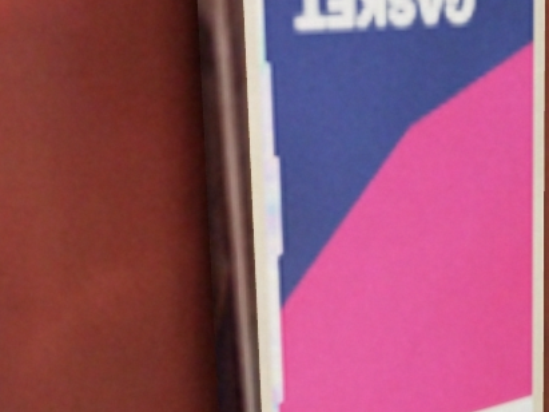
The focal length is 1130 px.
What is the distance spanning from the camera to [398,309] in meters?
0.287

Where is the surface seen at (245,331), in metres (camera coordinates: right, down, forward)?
(-0.007, 0.030, 0.267)

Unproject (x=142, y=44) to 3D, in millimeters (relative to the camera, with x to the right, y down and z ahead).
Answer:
(-31, -37, 262)

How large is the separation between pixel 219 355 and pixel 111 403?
0.098 feet

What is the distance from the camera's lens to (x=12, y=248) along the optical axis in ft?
0.814

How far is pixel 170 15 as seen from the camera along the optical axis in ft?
0.870

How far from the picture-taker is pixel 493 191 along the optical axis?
302 mm

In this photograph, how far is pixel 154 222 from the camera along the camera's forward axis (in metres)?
0.268

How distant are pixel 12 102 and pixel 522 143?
0.455 ft

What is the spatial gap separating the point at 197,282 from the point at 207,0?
68mm

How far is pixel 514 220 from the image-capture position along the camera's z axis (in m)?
0.308

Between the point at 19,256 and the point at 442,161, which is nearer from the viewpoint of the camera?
the point at 19,256

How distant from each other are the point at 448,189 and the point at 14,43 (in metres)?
0.116

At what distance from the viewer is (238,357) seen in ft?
0.891

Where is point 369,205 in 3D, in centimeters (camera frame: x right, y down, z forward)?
(2.3, 0.0, 27.8)

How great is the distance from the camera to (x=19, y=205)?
24.8cm

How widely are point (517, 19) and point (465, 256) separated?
64 millimetres

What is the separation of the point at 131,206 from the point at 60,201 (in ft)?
0.060

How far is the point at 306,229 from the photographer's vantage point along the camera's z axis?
0.268 m
